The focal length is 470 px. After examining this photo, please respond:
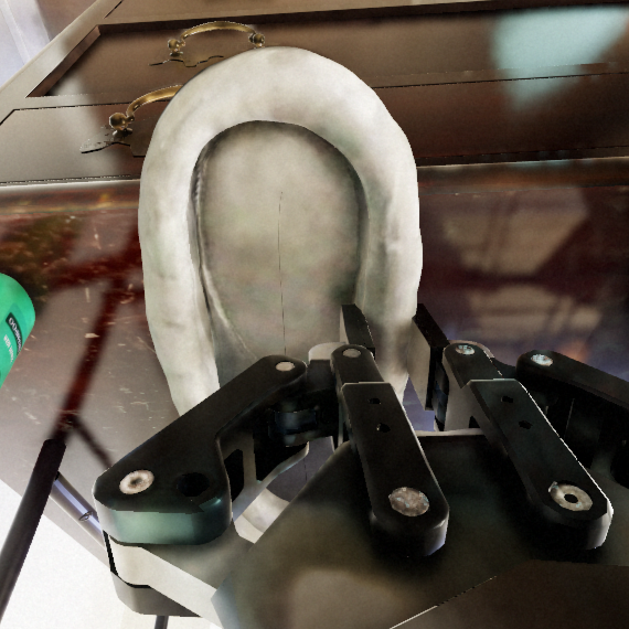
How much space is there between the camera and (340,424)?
106 mm

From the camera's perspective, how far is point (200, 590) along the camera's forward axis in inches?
2.92

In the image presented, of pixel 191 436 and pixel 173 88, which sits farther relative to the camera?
pixel 173 88

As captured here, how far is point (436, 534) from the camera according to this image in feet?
0.220

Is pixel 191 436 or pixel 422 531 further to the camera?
pixel 191 436

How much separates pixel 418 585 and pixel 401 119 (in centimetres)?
23.1

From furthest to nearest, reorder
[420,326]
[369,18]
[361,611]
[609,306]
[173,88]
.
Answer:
[369,18] → [173,88] → [609,306] → [420,326] → [361,611]

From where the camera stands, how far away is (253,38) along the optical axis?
1.130 ft

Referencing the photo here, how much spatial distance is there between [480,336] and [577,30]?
0.270 metres

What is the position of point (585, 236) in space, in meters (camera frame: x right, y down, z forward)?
(0.112, -0.032, 0.194)

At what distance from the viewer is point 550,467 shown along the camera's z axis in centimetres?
7.8

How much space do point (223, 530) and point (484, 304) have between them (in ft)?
0.574

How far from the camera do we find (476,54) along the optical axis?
32.4cm

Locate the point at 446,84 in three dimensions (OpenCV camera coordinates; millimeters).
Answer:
(77, -134, 275)

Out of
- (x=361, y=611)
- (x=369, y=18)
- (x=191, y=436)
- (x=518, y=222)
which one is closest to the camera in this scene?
(x=361, y=611)

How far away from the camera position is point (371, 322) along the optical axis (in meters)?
0.155

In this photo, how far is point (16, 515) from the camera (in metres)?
0.266

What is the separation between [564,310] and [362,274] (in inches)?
4.97

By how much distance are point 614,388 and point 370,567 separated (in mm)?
76

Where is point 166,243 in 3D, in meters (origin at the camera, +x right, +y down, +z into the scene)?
(-0.043, -0.021, 0.138)

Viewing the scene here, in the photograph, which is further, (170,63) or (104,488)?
(170,63)

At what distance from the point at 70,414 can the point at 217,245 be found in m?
0.188

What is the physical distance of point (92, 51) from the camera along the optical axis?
0.371m
